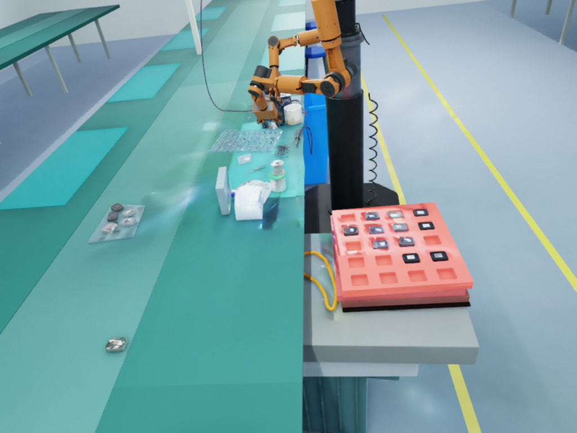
**Question:** What's the distance to the red tray at pixel (x=378, y=301) from the camera position (meters)?
**Answer:** 1.24

**Question:** Give the 3D distance separating the light grey slab at pixel (x=371, y=345) and the red tray at pixel (x=378, y=301). Give it in meters.
**Answer:** 0.14

**Question:** Please give distance of the surface at (x=377, y=363) from the surface at (x=271, y=341). Give it in meters.
**Answer:** 0.37

**Question:** At what distance from the camera does the light grey slab at pixel (x=371, y=345) appear (meters)?
**Answer:** 1.15

**Question:** What is the depth value of the surface at (x=54, y=210) (meters)?
**Answer:** 1.69

**Question:** What is the distance between the camera and the surface at (x=271, y=341) (meters)?
**Answer:** 1.06

